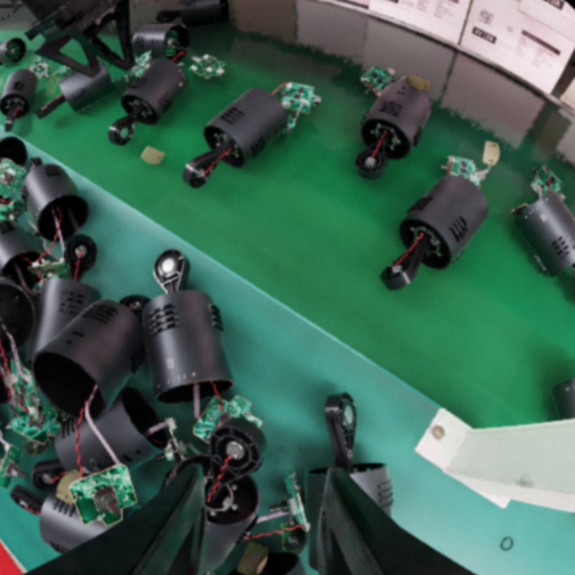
For alignment with the surface at [127, 53], would you move the gripper left or right? Answer in a sentence.
=> The surface at [127, 53] is positioned to the gripper's left.
Which way, up or down in the wrist camera picture, should the jaws move so they point straight at the surface at [127, 53]? Answer in a sentence.
=> For pointing at the surface at [127, 53], the required shift in the wrist image is up.
How far is the surface at [334, 417] laterally from where the fingertips are, in inches? Answer in a sentence.
=> The arm's lateral step to align the jaws with the surface at [334, 417] is 1.7 inches right.
